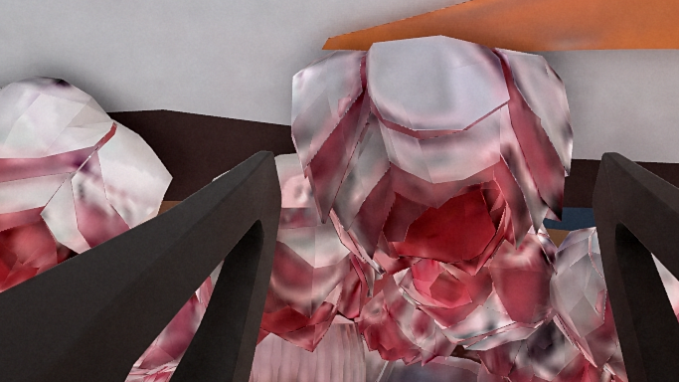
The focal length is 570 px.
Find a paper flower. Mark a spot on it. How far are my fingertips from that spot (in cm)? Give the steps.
Where the fingertips would meet: at (436, 174), depth ≈ 12.1 cm
Paper flower: at (409, 186), depth ≈ 9.7 cm
Ahead = object depth − fingertip depth = 9.7 − 12.1 = -2.4 cm
Right of the fingertips ≈ -0.6 cm
Down from the fingertips ≈ 0.0 cm
Distance = √(ahead² + right² + down²) = √((-2.4)² + (-0.6)² + 0.0²) = 2.5 cm
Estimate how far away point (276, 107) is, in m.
0.139
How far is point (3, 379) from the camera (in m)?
0.049
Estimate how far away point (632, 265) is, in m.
0.105
